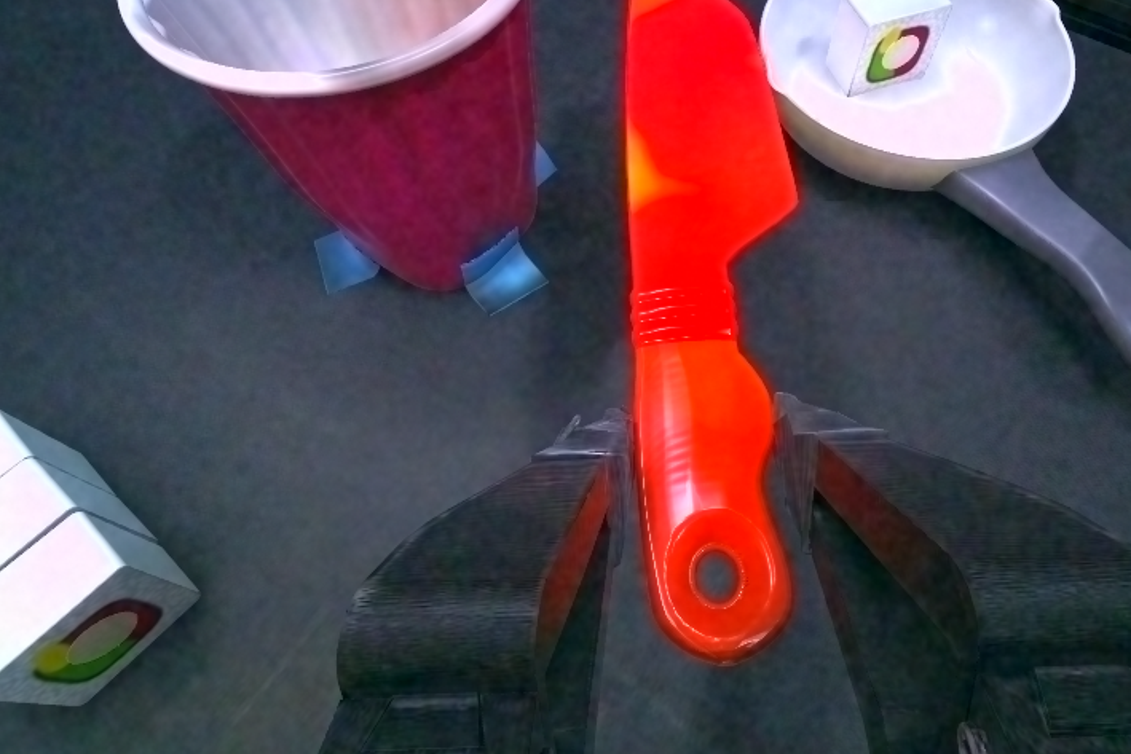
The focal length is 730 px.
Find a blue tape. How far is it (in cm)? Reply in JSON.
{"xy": [512, 271], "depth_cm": 26.2}
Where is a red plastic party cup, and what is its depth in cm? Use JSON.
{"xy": [315, 11], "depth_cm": 22.8}
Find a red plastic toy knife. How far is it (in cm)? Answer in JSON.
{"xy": [688, 496], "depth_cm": 13.4}
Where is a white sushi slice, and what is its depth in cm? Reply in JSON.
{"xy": [88, 632], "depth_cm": 17.7}
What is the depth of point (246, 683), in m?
0.195
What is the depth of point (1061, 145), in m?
0.294
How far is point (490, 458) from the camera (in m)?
0.227
